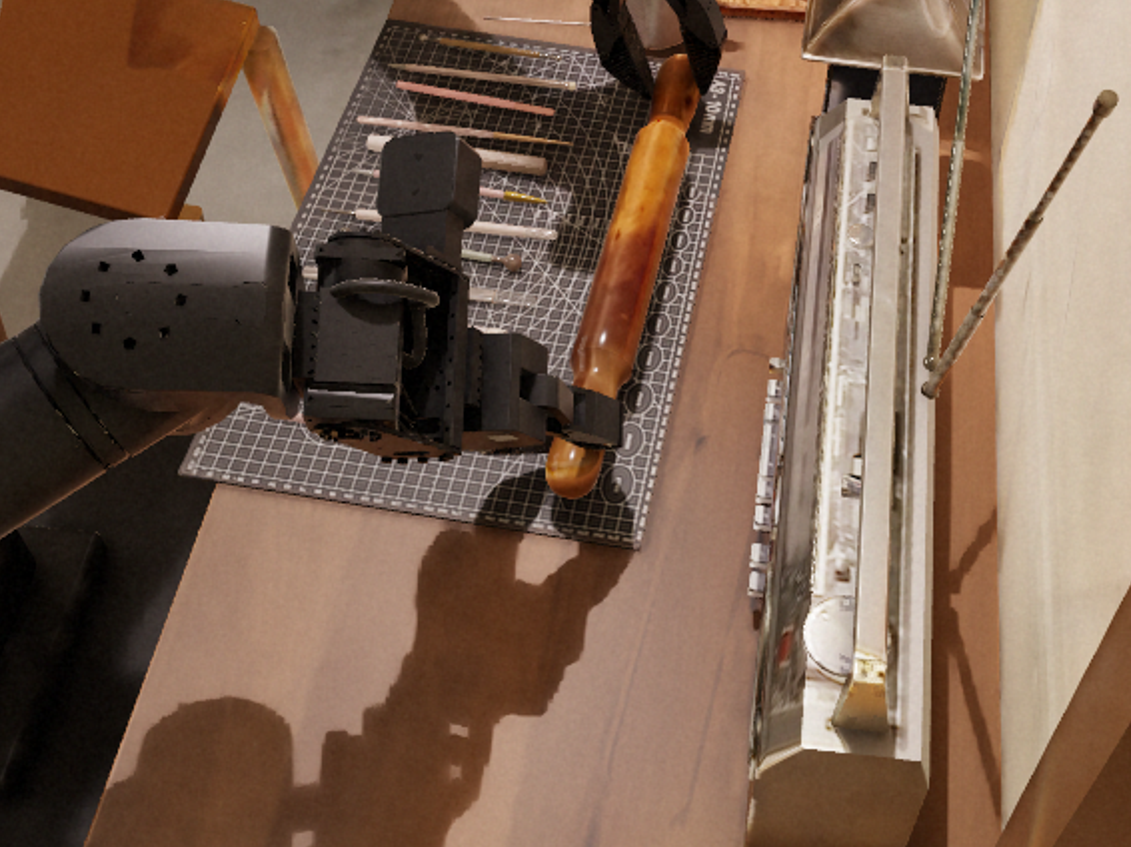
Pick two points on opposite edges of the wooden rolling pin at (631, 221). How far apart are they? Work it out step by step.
True span ≈ 4.2 cm
Edge pixels: (611, 216), (668, 231)
Apparent span = √((668 − 611)² + (231 − 216)²) = 59 px
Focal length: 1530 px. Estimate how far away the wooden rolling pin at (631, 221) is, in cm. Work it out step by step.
Distance from the camera = focal length × true span / apparent span = 1530 × 4.2 / 59 = 108.9 cm
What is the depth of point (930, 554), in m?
0.824
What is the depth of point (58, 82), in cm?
162.4
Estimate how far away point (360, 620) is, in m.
0.923
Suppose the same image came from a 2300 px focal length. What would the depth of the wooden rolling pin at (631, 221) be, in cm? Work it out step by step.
Distance from the camera = focal length × true span / apparent span = 2300 × 4.2 / 59 = 163.7 cm
